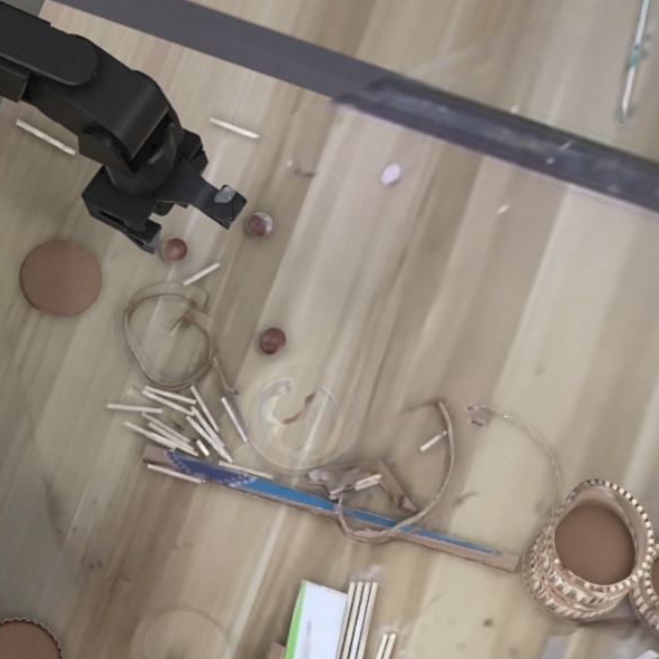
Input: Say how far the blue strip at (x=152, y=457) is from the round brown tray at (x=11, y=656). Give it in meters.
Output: Close to 0.22 m.
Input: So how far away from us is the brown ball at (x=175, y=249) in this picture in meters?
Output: 2.63 m, roughly.
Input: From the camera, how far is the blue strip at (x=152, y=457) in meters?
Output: The camera is 2.57 m from the blue strip at (x=152, y=457).
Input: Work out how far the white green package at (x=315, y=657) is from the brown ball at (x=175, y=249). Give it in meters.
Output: It comes to 0.40 m.
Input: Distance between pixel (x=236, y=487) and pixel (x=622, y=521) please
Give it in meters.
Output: About 0.34 m apart.
